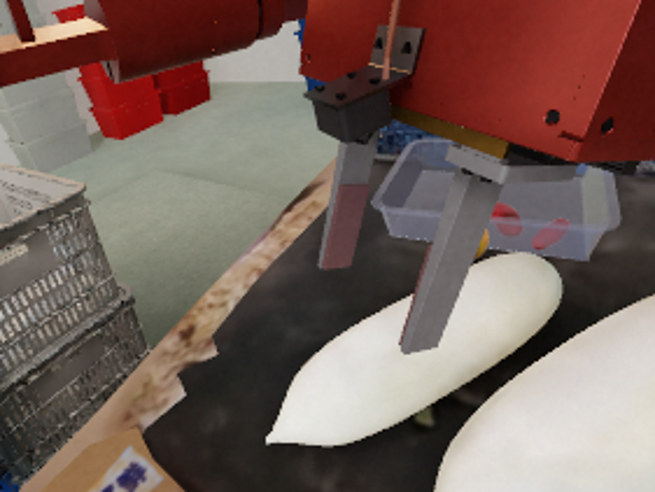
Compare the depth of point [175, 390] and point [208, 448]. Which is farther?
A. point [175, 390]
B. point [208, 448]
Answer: A
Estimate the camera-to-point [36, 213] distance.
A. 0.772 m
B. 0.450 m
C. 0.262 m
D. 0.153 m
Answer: A
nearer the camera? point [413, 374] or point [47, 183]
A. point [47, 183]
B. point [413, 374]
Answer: B
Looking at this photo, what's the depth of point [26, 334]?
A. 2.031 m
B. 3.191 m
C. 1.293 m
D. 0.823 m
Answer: D
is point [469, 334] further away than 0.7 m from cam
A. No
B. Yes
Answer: A
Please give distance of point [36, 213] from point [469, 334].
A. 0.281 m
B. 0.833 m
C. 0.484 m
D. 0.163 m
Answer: B
